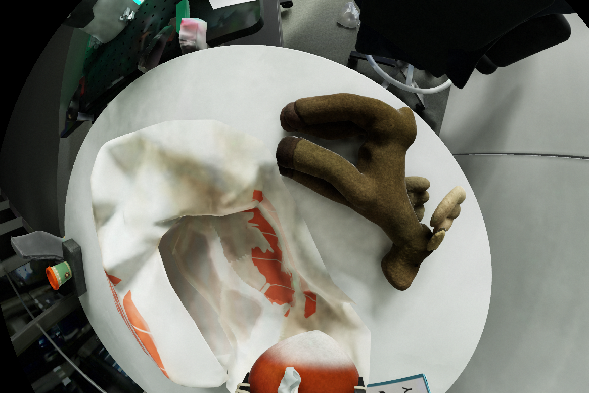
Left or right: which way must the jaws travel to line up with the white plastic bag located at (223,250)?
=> Left
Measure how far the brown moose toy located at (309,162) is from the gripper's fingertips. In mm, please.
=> 164mm
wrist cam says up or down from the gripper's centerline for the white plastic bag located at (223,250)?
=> Up
